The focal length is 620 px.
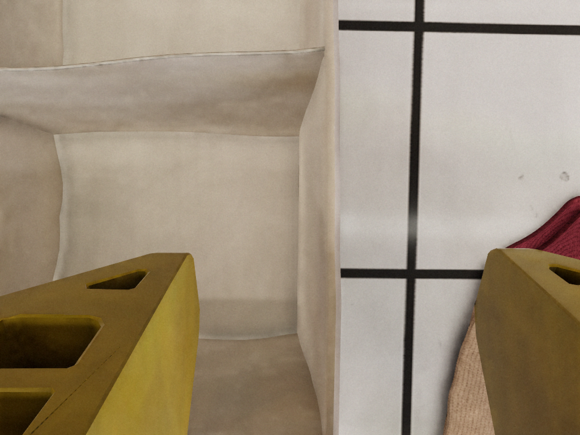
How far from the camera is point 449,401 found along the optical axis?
0.25 metres

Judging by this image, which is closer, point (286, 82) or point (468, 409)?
point (286, 82)

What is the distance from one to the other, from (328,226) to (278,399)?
0.169 ft

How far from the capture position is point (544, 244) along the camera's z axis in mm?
251

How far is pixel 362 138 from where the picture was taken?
25.1cm

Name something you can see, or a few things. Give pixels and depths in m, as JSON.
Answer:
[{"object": "beige sock", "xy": [547, 227], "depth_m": 0.252}]

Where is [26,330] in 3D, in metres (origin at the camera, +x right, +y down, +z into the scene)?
(-0.026, 0.011, 0.061)

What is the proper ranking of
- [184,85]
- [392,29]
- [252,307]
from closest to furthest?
[184,85]
[252,307]
[392,29]

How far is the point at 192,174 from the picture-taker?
198 millimetres

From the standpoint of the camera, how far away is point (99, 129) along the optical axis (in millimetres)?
190

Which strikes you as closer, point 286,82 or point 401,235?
point 286,82

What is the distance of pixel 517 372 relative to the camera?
0.07 m

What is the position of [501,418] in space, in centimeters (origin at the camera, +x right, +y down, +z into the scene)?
(2.6, 2.5, 7.7)

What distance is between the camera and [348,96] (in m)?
0.25

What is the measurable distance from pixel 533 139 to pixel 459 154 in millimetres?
31

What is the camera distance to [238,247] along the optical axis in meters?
0.20

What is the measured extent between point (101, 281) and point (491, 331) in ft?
0.16

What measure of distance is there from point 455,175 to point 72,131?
5.86 inches
